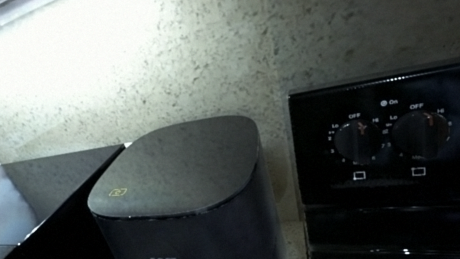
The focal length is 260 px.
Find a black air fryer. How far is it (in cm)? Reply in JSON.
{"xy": [192, 207], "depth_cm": 29.2}
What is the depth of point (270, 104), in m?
0.487
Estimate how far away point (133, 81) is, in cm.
54.2
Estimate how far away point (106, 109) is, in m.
0.599
